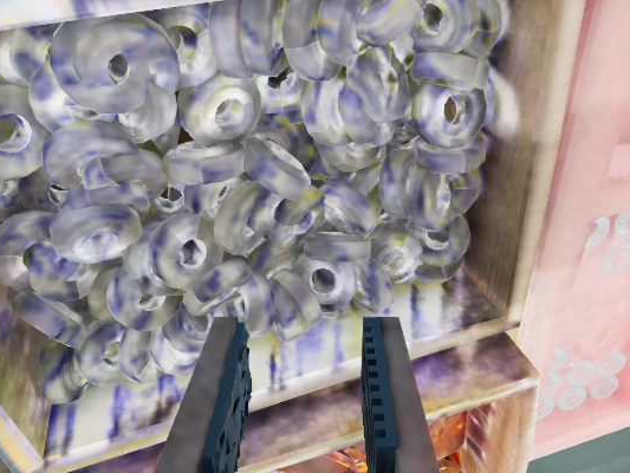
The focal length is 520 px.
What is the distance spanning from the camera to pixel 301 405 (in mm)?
165

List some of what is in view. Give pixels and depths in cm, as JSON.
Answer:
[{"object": "ring", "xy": [23, 146], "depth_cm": 12.3}, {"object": "clear washer", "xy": [610, 254], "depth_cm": 21.3}]

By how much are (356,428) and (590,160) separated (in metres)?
0.113

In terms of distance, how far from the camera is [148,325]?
155 mm

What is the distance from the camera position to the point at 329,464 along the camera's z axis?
221 mm

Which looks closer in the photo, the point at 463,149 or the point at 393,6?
the point at 393,6

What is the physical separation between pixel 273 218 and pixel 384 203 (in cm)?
3.4

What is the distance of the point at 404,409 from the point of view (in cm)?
10.0

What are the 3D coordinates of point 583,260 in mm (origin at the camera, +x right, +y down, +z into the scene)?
(113, 10, 214)

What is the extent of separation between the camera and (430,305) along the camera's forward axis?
0.598 ft

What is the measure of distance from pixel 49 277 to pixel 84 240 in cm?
1.8

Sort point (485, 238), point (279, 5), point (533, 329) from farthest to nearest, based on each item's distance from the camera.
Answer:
1. point (533, 329)
2. point (485, 238)
3. point (279, 5)

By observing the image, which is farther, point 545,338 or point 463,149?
point 545,338

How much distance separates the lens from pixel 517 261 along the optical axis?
160 mm

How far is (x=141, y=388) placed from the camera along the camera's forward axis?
166 mm

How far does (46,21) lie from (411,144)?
11.9 centimetres

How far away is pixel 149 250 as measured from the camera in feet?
0.476

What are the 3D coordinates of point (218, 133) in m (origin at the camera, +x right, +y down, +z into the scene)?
(-0.026, -0.027, 0.137)
